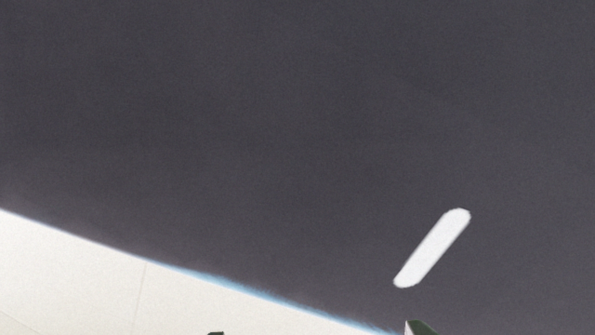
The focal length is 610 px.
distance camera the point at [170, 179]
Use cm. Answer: 18.5 cm
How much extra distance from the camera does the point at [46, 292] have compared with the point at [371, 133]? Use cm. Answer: 127.3 cm
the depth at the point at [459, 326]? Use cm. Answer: 22.5 cm
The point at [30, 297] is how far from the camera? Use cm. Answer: 145.5 cm
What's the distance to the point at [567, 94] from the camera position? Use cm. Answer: 16.9 cm
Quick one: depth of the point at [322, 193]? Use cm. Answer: 18.8 cm
